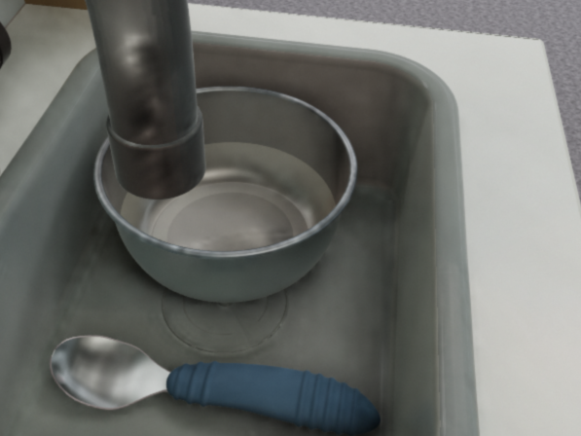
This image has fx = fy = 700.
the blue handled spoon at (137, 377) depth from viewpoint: 11.5 inches
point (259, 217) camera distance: 14.3 inches
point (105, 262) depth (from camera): 13.3 inches
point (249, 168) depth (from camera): 15.0 inches
